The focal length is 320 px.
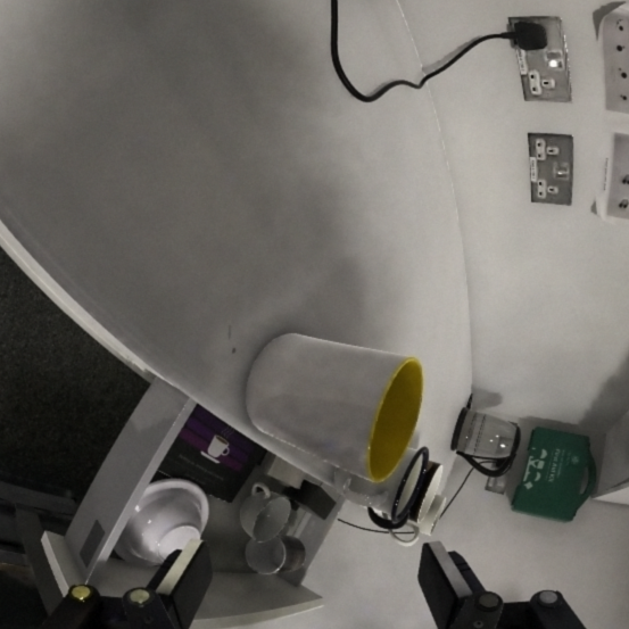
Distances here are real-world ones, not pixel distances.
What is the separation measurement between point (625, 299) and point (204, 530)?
3.234 feet

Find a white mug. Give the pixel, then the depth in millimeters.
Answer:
(355,432), 159 millimeters

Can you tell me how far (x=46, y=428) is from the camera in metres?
0.721

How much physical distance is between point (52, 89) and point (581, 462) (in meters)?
1.505

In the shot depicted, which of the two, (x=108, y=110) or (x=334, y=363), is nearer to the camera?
(x=108, y=110)

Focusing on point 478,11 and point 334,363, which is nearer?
point 334,363

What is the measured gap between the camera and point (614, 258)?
1.514 feet

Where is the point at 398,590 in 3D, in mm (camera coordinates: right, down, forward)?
(319, 1059, 891)

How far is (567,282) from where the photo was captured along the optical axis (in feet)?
1.913

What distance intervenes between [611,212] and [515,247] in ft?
0.773

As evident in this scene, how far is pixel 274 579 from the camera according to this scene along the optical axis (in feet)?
1.809

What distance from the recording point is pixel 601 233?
449mm

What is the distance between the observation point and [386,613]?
0.840 m

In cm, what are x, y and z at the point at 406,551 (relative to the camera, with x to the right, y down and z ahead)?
(35.9, 92.6, 99.5)

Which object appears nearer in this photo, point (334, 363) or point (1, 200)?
point (1, 200)

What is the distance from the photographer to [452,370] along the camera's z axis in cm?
75.8

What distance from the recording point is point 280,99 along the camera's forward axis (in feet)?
0.650

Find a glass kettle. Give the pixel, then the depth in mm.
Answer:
(497,441), 890 mm

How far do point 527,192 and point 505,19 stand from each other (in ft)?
1.066
